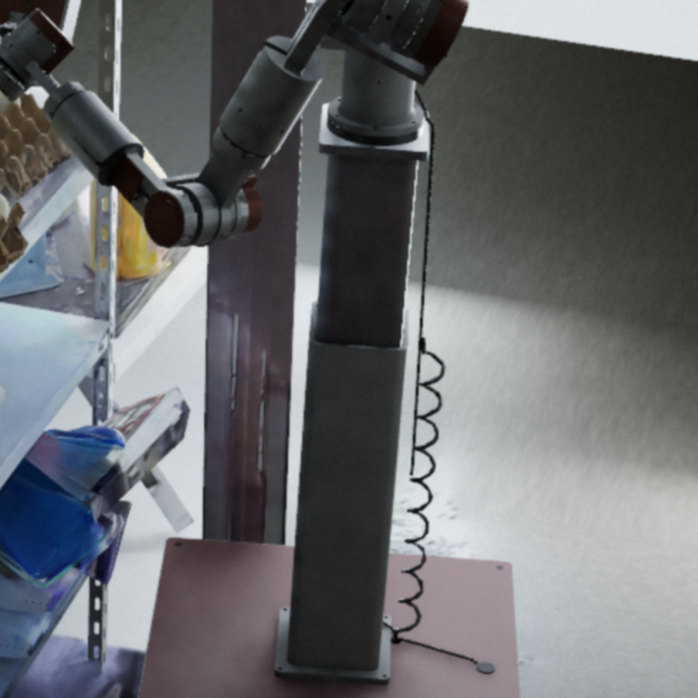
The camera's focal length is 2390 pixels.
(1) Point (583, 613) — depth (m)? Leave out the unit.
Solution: 4.41
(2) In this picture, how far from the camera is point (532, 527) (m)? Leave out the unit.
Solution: 4.67
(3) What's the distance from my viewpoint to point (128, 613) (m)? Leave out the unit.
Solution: 4.31
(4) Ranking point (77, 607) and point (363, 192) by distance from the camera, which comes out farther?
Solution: point (77, 607)
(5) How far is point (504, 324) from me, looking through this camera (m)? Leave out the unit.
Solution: 5.43
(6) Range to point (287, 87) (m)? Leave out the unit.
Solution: 2.86
